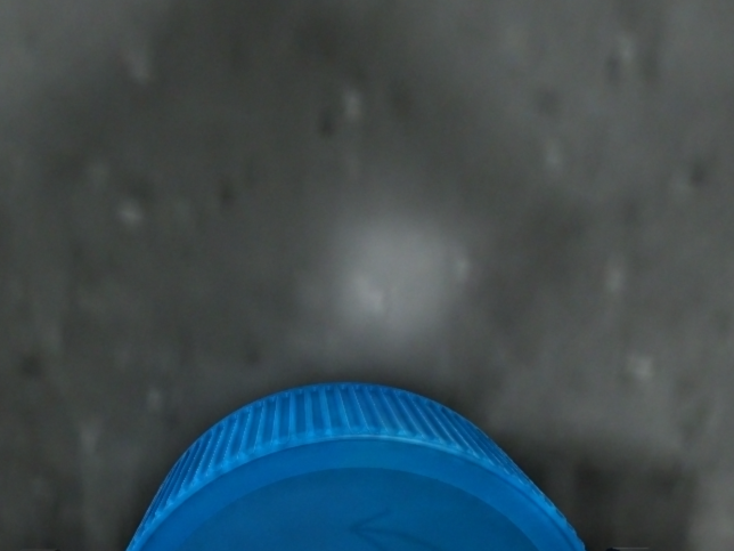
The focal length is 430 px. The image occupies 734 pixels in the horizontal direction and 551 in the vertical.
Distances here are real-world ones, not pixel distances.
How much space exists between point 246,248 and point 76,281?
0.028m

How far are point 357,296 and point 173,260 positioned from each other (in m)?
0.030

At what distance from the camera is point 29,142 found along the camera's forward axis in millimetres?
61

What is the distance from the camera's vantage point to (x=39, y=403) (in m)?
0.064

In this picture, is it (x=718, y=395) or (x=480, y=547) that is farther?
(x=718, y=395)

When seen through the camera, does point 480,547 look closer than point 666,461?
Yes

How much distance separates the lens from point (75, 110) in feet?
0.202

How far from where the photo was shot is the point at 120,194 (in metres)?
0.064

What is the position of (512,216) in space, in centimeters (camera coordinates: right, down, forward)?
(2.2, -0.9, 7.5)

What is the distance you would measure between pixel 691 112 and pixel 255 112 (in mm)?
67

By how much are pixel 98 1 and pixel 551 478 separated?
10.6 cm

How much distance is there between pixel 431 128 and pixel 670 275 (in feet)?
0.151

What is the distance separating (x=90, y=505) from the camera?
0.218 feet

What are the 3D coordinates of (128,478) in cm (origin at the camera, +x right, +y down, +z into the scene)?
(-4.2, 3.5, 6.7)

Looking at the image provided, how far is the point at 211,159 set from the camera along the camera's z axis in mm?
66

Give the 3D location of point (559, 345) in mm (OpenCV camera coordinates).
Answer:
(30, 12, 78)

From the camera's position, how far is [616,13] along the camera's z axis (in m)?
0.075

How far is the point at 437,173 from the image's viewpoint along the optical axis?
0.237ft

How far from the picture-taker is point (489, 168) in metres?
0.074

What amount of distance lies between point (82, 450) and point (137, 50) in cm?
6.6
